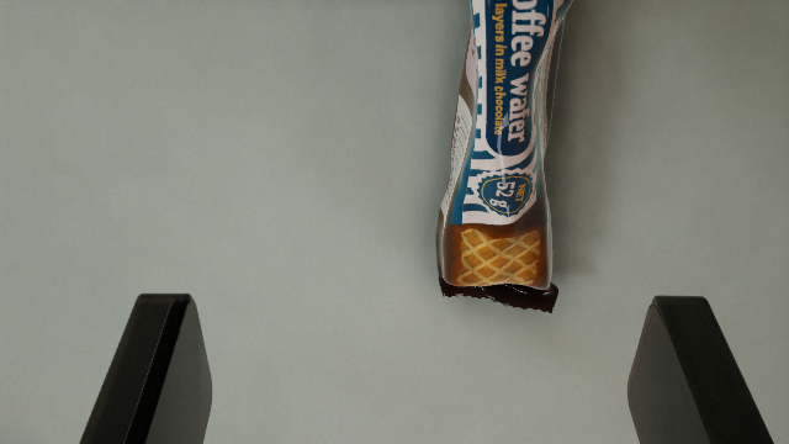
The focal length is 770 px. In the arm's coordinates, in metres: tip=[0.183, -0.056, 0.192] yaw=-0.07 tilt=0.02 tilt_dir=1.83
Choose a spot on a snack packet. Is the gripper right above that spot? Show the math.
Snack packet: at (503, 75)
Spot straight below the gripper: (411, 41)
Offset right in the image ≈ 0.019 m
Offset up in the image ≈ 0.006 m (as if seen from straight overhead; perspective puts the point's pixel below the landing spot)
Image right, in the arm's axes = (cos(yaw), sin(yaw)) = (cos(-0.07), sin(-0.07)) = (0.998, -0.070)
Image up, in the arm's axes = (-sin(yaw), cos(yaw)) = (0.070, 0.998)
Move = offset right × image right + offset up × image up = 0.019 × (0.998, -0.070) + 0.006 × (0.070, 0.998) = (0.019, 0.005) m
Target = tip + move = (0.183, -0.056) + (0.019, 0.005) = (0.202, -0.051) m
Length of the move = √(0.019² + 0.005²) = 0.01965 m
Lined up (within 0.02 m)? 0.01965 < 0.02, so yes
